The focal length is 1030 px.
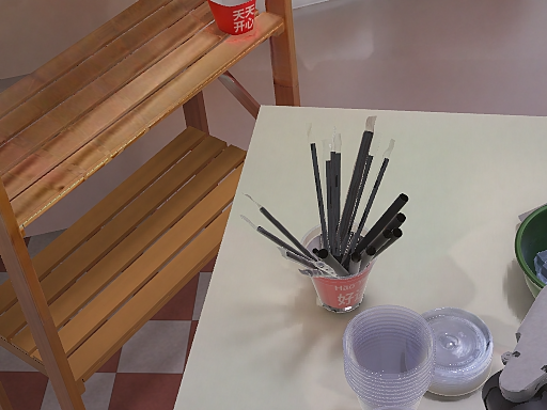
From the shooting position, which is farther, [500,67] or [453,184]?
[500,67]

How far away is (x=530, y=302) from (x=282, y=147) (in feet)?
1.434

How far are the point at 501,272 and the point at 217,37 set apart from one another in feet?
2.293

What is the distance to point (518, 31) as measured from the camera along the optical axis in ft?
7.826

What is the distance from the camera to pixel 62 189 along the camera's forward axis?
4.888 ft

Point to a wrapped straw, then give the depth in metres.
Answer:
[364, 177], 1.234 metres

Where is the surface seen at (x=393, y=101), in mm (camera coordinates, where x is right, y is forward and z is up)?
(286, 2443, 245)

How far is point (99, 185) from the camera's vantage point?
241.0 cm

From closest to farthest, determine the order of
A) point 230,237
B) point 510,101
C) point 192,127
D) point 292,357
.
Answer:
point 292,357, point 230,237, point 192,127, point 510,101

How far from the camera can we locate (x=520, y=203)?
1.380 meters

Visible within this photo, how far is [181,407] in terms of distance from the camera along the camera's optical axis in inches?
46.65

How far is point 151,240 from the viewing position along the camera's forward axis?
192.0 centimetres

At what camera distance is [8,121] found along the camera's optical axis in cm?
162.6

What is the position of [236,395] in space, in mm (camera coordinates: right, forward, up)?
(-43, 1191, -221)

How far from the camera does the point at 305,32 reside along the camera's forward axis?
225.1 centimetres

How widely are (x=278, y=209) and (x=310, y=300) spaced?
17.1cm

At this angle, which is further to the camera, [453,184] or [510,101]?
[510,101]
